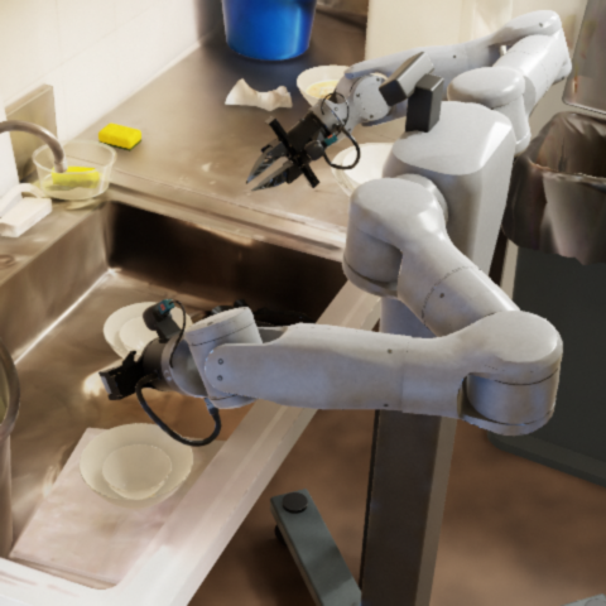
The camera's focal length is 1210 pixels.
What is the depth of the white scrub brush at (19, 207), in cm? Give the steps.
Real span ≈ 6.9 cm
Edge pixels: (7, 192), (32, 225)
Span in pixels = √((32 - 7)² + (225 - 192)²) = 41 px
Distance = focal length · real span / span in pixels = 1210 · 6.9 / 41 = 203.6 cm
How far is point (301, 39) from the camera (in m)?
2.73
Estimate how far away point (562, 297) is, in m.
2.75
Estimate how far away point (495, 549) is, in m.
2.78
